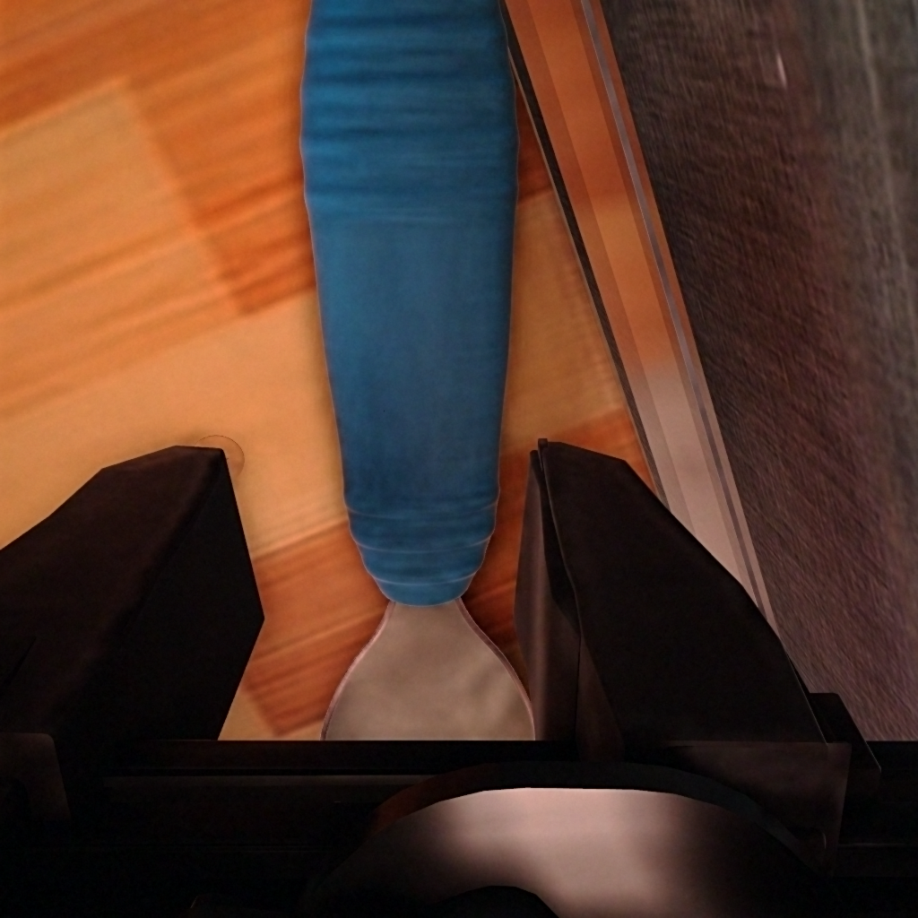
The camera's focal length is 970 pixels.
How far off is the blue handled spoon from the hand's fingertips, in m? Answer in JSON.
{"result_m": 0.032}
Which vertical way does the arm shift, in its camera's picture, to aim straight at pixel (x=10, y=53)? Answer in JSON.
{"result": "up"}
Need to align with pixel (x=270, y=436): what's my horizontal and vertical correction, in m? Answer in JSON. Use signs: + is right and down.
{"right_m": -0.017, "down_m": -0.003}
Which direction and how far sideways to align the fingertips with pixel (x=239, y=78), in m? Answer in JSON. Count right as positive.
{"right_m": -0.017}
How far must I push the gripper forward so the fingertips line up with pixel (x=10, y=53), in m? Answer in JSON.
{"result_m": 0.019}
